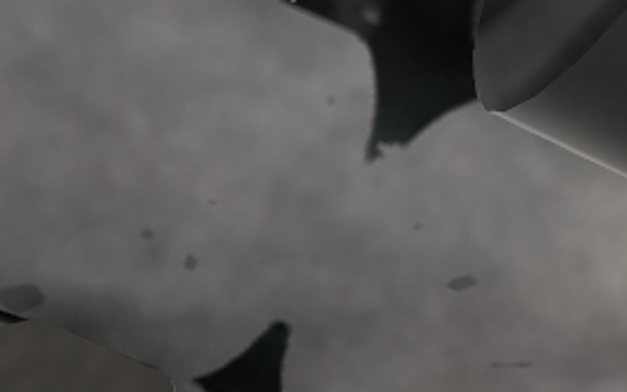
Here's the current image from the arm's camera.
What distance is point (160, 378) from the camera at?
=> About 10.0 centimetres
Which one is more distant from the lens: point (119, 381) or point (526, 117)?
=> Point (119, 381)
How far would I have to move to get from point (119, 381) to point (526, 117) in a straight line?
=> About 6.6 centimetres
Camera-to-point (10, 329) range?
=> About 10.8 centimetres
